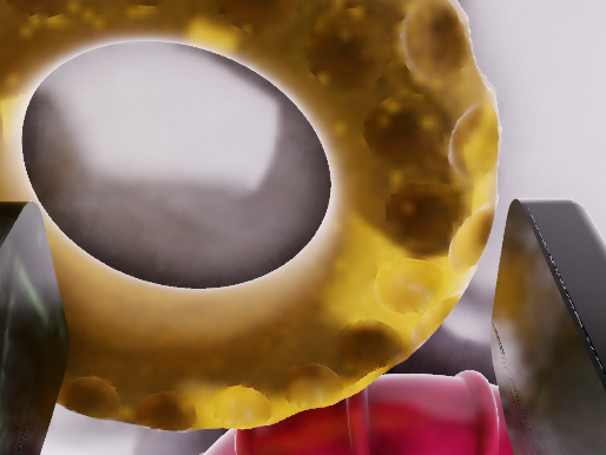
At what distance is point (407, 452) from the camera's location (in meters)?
0.12

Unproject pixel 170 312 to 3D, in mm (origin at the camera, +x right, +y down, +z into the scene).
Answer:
(-20, 13, 113)

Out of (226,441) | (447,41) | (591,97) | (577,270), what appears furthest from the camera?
(226,441)

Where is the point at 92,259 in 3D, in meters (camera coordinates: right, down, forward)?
(-0.033, 0.005, 0.116)

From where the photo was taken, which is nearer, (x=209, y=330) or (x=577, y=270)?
(x=577, y=270)

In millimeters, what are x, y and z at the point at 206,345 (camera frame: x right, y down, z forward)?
(-14, 17, 109)

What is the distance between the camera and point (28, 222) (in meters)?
0.07

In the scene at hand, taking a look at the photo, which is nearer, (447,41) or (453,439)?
(447,41)

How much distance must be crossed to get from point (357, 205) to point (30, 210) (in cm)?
3.9

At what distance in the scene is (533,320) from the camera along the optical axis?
66mm

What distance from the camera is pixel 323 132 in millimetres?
89

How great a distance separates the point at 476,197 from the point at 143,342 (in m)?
0.05

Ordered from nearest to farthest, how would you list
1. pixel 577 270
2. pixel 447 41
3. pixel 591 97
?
pixel 577 270
pixel 447 41
pixel 591 97

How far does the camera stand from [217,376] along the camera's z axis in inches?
4.25

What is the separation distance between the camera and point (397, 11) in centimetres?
7.8

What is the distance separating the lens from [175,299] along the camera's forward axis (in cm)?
11.5

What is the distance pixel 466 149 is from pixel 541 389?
0.04 meters

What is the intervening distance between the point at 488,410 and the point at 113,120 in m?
0.07

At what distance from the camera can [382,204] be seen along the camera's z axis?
0.296 ft

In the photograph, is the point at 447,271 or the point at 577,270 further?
the point at 447,271

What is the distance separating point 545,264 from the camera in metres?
0.06

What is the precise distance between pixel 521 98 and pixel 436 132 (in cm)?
2.7
